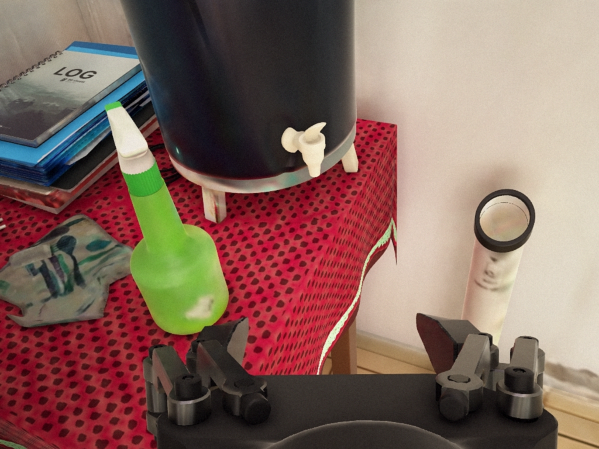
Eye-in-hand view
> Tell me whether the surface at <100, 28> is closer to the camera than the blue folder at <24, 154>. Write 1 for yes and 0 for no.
0
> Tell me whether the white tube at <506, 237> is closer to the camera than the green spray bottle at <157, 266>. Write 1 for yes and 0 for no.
0
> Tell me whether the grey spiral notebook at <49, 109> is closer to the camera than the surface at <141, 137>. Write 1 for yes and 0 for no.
0
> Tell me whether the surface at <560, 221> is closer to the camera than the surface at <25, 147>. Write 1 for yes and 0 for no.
0
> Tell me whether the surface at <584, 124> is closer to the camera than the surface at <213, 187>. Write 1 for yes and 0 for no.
0
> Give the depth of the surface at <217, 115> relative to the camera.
19.9 in
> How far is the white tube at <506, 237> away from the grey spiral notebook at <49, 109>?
28.5 in
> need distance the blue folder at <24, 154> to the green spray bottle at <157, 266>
12.4 in
